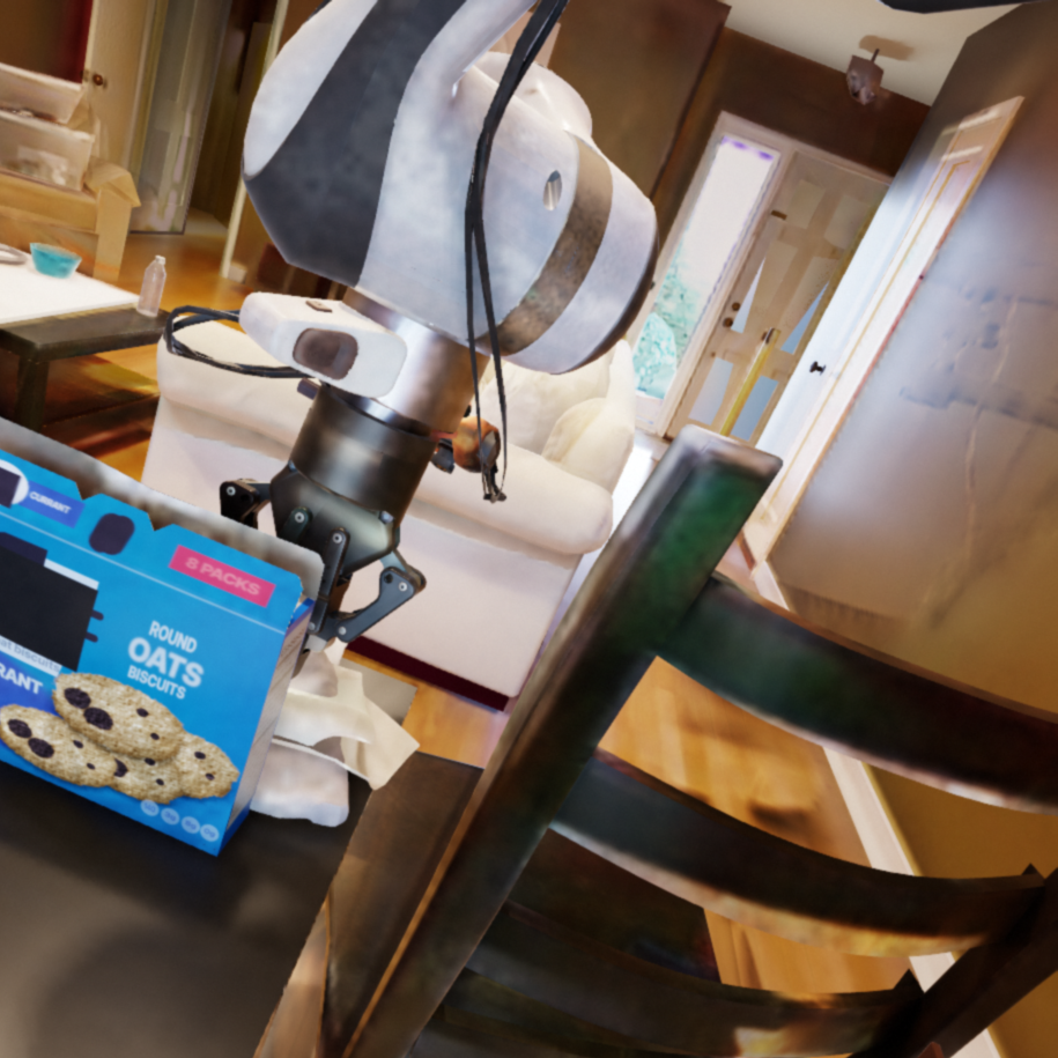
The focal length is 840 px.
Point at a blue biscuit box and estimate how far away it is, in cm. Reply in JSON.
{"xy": [19, 552], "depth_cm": 40.9}
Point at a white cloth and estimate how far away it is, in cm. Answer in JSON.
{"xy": [288, 792], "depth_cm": 48.4}
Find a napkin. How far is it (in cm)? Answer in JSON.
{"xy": [315, 718], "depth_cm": 51.4}
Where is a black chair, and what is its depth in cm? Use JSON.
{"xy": [491, 934], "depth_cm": 53.5}
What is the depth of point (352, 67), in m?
0.277
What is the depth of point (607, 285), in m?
0.348
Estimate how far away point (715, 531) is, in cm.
36.9
